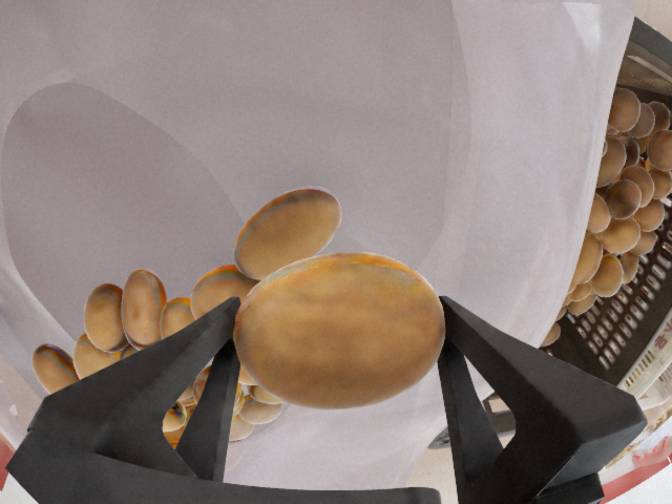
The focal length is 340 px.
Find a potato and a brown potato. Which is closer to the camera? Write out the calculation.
Potato: at (311, 213), depth ≈ 19.0 cm
Brown potato: at (331, 315), depth ≈ 8.6 cm
Depths: 8.6 < 19.0
Answer: brown potato
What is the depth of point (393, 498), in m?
0.035
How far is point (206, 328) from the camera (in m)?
0.085
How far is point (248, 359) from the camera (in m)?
0.094
